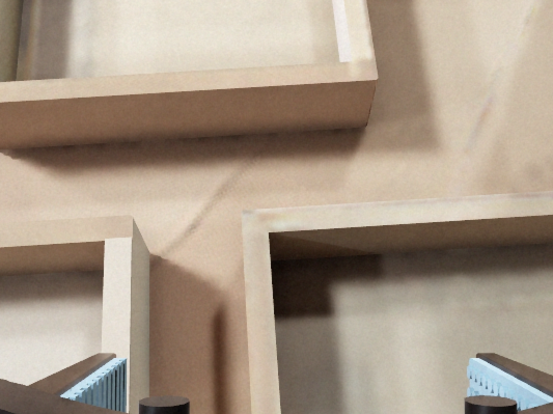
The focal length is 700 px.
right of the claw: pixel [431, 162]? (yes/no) Yes.
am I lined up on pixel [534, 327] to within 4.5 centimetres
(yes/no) No.
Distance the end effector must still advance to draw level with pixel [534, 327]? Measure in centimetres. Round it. Counting only the direction the gripper points, pixel [534, 327] is ahead of the jaw tips by 10 centimetres.
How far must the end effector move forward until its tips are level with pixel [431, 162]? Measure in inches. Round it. The along-axis distance from the fingertips to pixel [431, 162] works out to 6 inches.
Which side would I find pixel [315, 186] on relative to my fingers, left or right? In this image, pixel [315, 186] sits on the gripper's right.
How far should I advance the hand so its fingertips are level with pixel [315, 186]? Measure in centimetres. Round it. Projected onto the approach axis, the distance from the fingertips to pixel [315, 186] comes to 14 centimetres.
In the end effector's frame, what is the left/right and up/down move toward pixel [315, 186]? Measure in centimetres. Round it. Aligning the claw with pixel [315, 186] in the gripper's own frame takes 1 centimetre right and 7 centimetres up.
